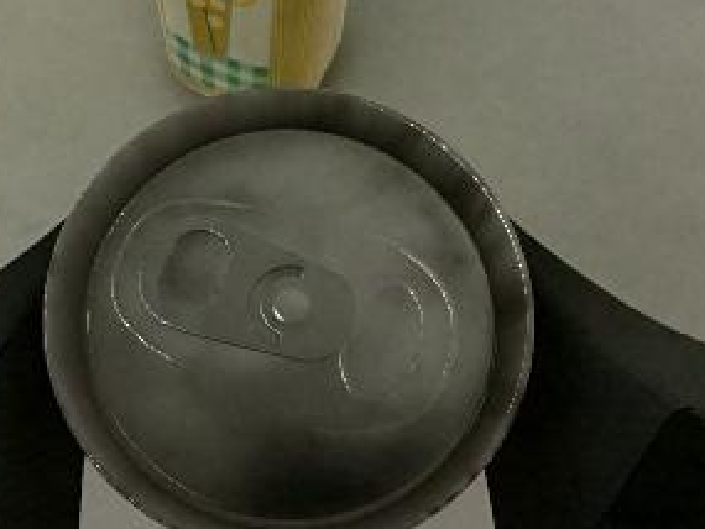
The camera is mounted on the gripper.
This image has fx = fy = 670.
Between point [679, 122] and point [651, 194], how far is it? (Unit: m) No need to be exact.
0.04m
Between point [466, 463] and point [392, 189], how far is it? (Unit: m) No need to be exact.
0.03m
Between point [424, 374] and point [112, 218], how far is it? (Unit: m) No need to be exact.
0.04m
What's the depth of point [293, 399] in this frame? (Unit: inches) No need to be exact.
3in
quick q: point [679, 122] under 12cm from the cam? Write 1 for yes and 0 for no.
0
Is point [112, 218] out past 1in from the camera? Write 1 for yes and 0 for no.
1
